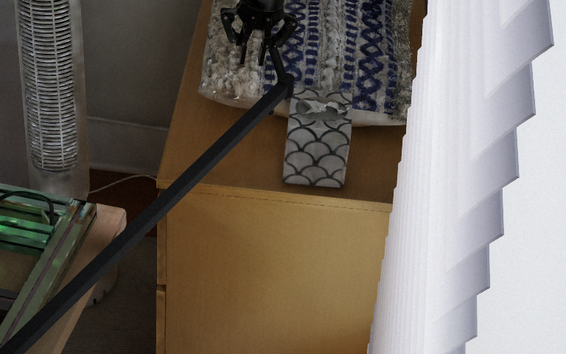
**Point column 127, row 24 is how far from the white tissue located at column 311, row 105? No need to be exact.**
1.1 m.

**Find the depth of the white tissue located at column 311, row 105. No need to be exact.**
1.9 m.

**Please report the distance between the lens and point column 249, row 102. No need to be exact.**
2.0 m.

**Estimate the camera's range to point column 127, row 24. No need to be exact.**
2.8 m.

